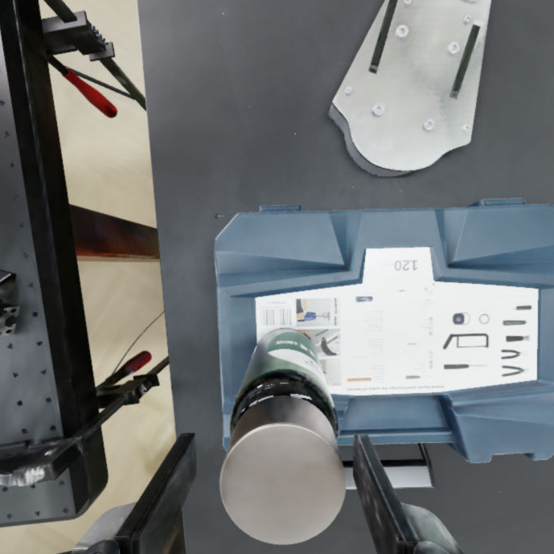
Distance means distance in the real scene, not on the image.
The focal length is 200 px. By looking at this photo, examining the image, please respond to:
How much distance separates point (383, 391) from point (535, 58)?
0.498 m

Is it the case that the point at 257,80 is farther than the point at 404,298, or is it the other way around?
the point at 257,80

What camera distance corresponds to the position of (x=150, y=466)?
113.7cm

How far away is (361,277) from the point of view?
190 millimetres

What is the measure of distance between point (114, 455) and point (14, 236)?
4.921ft

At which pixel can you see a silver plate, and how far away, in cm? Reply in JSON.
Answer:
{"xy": [410, 115], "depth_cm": 23.9}

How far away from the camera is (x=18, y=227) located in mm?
209

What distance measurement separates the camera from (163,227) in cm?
29.1

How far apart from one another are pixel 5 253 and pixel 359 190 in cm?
40.9

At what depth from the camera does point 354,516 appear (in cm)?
30.6

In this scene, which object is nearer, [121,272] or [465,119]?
[465,119]

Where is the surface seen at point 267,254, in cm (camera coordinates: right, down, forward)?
(-0.8, -2.3, 19.4)

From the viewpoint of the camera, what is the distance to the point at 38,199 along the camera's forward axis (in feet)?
0.710

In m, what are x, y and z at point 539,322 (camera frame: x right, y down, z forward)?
(0.271, 0.046, 0.187)

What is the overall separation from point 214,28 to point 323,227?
1.102 ft

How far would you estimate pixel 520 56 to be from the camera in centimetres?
24.5

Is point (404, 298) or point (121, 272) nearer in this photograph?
point (404, 298)

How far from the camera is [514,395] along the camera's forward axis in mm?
190

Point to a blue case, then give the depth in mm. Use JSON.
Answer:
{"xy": [434, 348], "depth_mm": 194}
